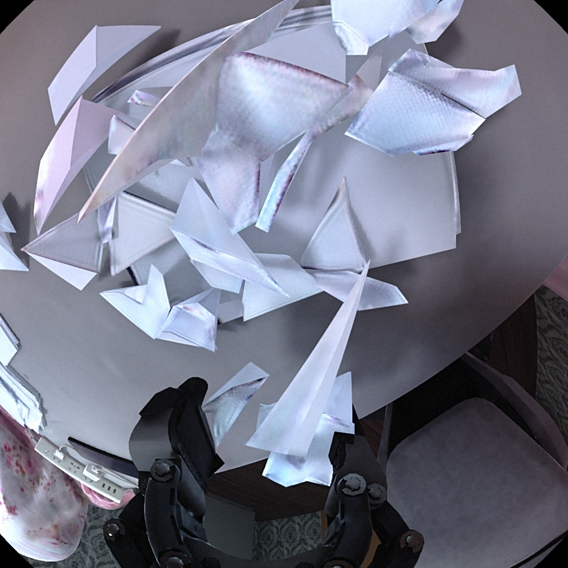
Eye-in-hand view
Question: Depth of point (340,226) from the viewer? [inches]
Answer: 5.2

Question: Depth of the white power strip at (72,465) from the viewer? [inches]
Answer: 13.0

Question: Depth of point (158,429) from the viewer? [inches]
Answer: 2.9

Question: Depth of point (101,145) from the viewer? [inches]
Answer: 4.5

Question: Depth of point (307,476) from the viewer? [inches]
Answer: 4.6

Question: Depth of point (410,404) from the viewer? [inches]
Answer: 20.4

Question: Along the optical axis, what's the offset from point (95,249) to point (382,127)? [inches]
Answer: -1.1

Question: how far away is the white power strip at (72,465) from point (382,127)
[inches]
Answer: 28.0

